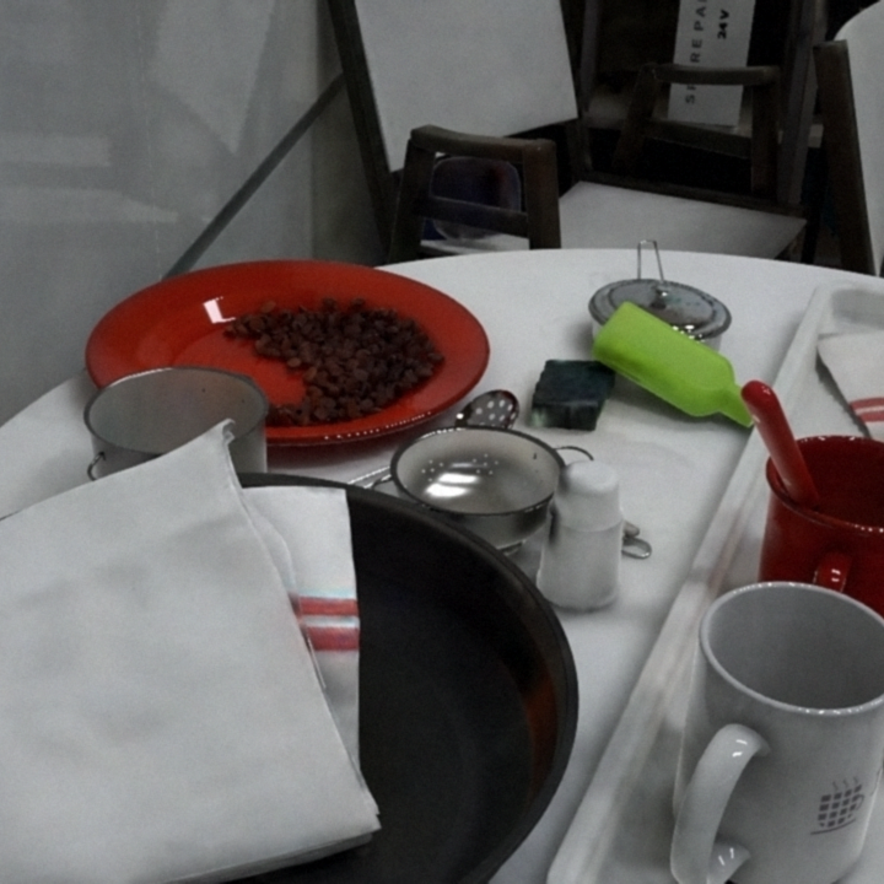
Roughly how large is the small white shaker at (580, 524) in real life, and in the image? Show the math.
Actual size: about 7.8 cm
Endpoints: (577, 609), (583, 460)
Size in pixels = sqrt((583 - 577)^2 + (609 - 460)^2) = 149 px
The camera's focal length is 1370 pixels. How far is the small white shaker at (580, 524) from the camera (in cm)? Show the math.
Distance = focal length * actual size / size in pixels = 1370 * 7.8 / 149 = 71.7 cm
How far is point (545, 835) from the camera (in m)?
0.573
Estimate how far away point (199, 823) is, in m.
0.520
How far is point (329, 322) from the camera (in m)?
0.947
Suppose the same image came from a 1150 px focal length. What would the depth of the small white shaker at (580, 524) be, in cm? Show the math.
Distance = focal length * actual size / size in pixels = 1150 * 7.8 / 149 = 60.2 cm
